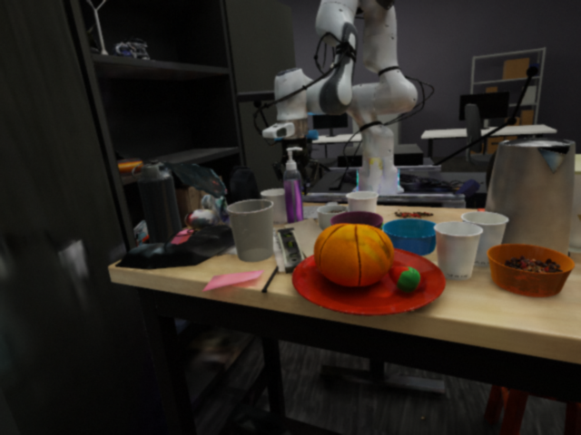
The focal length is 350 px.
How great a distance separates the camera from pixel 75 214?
1022 mm

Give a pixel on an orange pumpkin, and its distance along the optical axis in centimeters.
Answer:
[336, 257], 56.7 centimeters

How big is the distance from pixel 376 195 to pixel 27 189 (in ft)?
2.93

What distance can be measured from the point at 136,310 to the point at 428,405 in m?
1.28

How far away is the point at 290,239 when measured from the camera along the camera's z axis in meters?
0.82

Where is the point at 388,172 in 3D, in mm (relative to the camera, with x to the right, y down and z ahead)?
(351, -160, 1249)

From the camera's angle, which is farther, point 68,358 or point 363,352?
point 68,358

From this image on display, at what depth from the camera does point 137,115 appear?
156.3cm

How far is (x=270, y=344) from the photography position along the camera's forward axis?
1379 millimetres

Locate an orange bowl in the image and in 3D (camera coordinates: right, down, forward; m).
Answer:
(516,273), at (0.351, 0.086, 0.543)

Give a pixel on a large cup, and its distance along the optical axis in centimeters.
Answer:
(256, 247), 73.9 centimeters

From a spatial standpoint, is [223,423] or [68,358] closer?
[68,358]

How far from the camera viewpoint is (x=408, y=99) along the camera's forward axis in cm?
113.3

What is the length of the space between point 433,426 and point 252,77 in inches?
72.45

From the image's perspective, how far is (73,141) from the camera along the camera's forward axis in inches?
39.55

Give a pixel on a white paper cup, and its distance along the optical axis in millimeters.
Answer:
[365, 199], 841 millimeters

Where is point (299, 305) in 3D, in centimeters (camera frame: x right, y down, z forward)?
(1.5, 15.5, 61.4)

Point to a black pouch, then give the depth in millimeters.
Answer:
[195, 244], 803 millimeters

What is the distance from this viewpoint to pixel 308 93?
98.3 cm

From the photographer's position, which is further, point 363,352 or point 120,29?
point 120,29

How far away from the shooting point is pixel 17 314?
896 millimetres

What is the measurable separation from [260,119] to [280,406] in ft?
4.72
